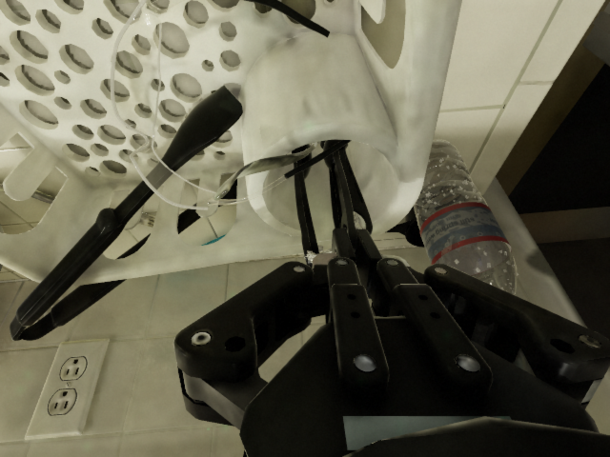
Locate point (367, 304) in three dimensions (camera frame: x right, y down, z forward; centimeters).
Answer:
(2.0, 2.4, 9.7)

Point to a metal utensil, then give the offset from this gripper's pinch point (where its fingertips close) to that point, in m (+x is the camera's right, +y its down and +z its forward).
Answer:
(279, 161), offset (-0.039, -0.047, 0.001)

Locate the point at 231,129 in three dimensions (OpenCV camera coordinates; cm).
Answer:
(-6.8, -9.1, 28.4)

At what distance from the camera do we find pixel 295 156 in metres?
0.19

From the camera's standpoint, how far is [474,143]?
334 mm

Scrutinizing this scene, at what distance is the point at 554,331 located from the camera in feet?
0.31

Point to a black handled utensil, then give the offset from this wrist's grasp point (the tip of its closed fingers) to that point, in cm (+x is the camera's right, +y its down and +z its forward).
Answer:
(69,268), offset (-22.2, 2.4, 8.3)

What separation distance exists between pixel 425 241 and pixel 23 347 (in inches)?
21.71

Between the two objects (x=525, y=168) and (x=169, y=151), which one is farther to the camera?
(x=525, y=168)

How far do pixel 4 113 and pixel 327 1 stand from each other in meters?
0.27

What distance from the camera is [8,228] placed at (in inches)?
15.47

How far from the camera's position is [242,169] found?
142 millimetres

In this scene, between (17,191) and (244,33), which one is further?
(17,191)

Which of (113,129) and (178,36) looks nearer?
(178,36)

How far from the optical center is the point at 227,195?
30.9 centimetres

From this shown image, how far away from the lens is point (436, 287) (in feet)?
0.40

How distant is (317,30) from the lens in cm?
20.1

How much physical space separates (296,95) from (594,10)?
24.2 cm

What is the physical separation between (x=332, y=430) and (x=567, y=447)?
41 mm
